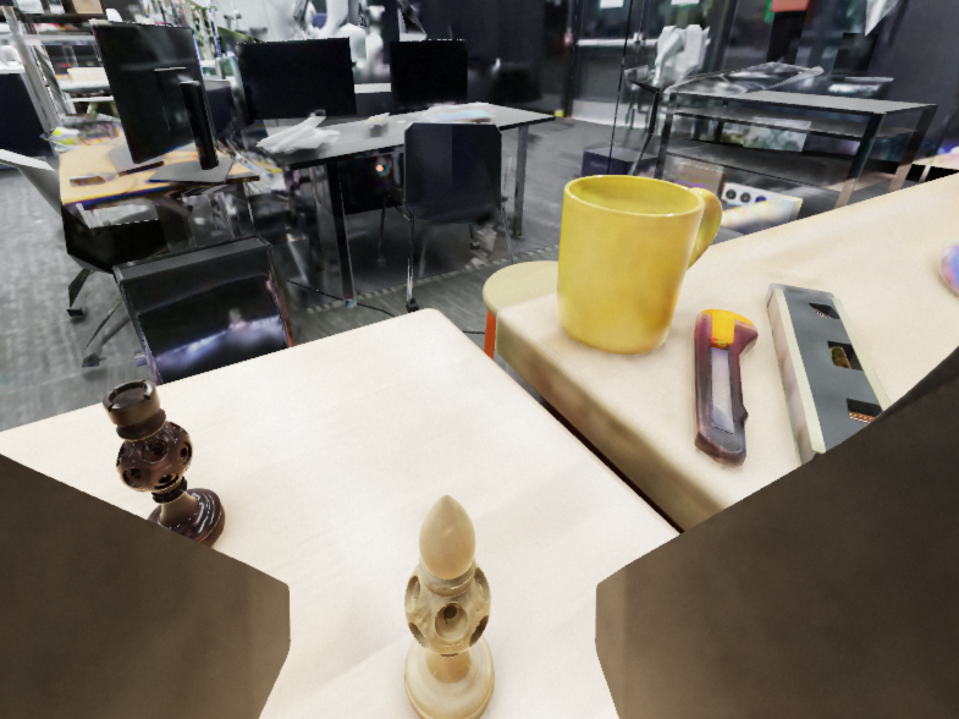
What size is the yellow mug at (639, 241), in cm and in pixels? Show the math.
Physical size ~ 12.7 cm
Edges: (629, 354), (645, 177)
Apparent size = sqrt((645 - 629)**2 + (354 - 177)**2) = 178 px
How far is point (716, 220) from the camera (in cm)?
33.8
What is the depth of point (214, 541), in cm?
19.8
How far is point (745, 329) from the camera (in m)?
0.322
